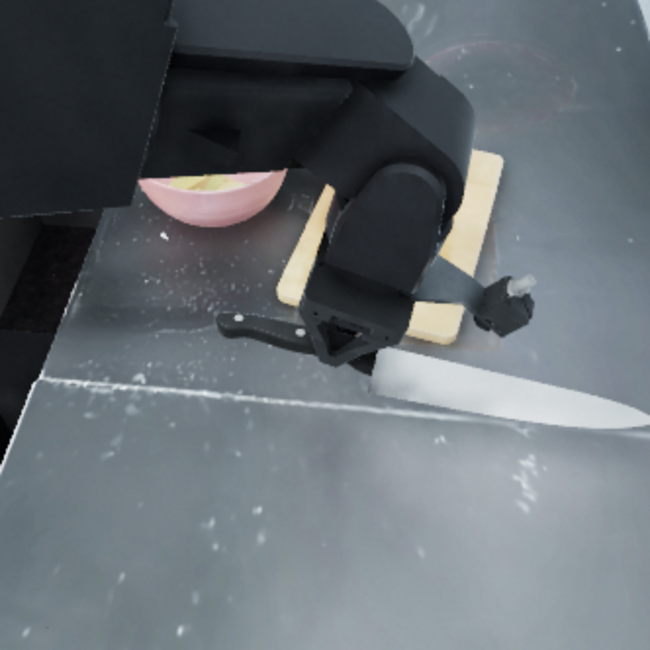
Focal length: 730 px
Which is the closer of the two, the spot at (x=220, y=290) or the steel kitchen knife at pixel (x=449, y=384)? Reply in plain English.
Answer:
the steel kitchen knife at pixel (x=449, y=384)
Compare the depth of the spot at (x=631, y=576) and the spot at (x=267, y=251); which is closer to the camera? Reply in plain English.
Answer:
Pretty sure it's the spot at (x=631, y=576).
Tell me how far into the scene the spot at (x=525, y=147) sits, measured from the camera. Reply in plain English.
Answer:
Around 798 millimetres.
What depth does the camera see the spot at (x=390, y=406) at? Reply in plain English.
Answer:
It's about 573 millimetres away.
